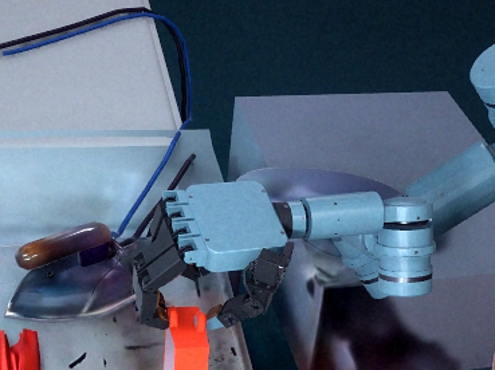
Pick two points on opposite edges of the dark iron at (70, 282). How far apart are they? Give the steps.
Real size ≈ 13.8 cm
Edge pixels: (70, 227), (70, 321)
Size in pixels = 321 − 227 = 94 px
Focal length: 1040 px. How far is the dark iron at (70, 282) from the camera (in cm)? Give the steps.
Distance from the camera = focal length × real size / size in pixels = 1040 × 13.8 / 94 = 152.7 cm
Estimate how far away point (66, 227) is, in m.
1.781
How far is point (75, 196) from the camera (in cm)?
185.4
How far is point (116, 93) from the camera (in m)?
2.095
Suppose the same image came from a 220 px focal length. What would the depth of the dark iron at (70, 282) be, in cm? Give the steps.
Distance from the camera = focal length × real size / size in pixels = 220 × 13.8 / 94 = 32.3 cm
